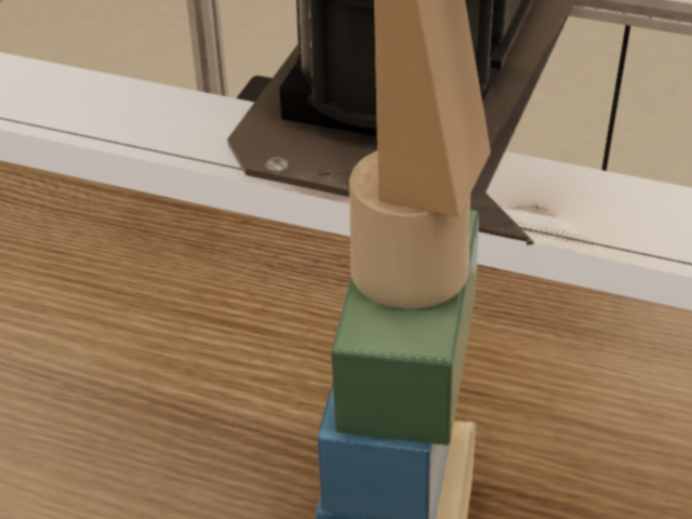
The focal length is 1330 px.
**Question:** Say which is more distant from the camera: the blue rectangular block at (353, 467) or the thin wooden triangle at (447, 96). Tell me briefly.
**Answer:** The blue rectangular block is farther.

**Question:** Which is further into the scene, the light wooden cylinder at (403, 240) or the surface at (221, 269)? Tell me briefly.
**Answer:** The more distant is the surface at (221, 269).

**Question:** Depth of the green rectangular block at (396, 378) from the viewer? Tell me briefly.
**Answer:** I'd say 32.5 centimetres.

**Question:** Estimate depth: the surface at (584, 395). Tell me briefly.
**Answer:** 47.2 centimetres.

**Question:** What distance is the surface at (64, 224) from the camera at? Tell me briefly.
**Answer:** I'd estimate 55.5 centimetres.

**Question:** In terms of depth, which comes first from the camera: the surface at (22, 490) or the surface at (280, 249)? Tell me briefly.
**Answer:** Should be the surface at (22, 490).

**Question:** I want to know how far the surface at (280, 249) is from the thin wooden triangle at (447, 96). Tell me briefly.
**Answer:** approx 24.7 centimetres

